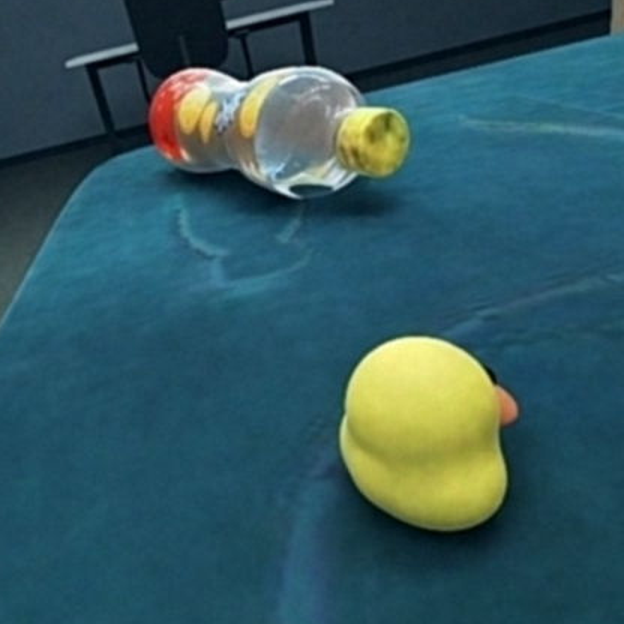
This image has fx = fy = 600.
> Tell me how far into the scene the small yellow toy located at 431,428 sits, measured from the camera.
A: 0.059 m
B: 0.109 m
B
> Depth of pixel 57,272 from the viewer?
A: 0.591 m
B: 0.292 m
B
> If you measured straight from the small yellow toy located at 431,428 to pixel 539,575 with a ruler, what would you get, in m?
0.032 m
